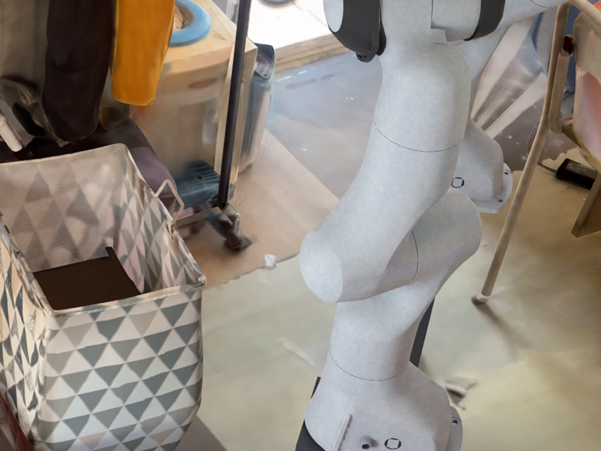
Taking depth into account, what's the distance between the dark coat at (x=60, y=37) and the clothes rack at (x=219, y=201) (m)? Format: JSON
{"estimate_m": 0.71}
Find the real distance, not the image one, between the point at (x=430, y=428) and the point at (x=229, y=199). Use m. Format: JSON
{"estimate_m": 1.22}
Okay, the clothes rack at (x=219, y=201) versus the dark coat at (x=60, y=37): which one's closer to the camera? Format: JSON
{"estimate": "dark coat"}
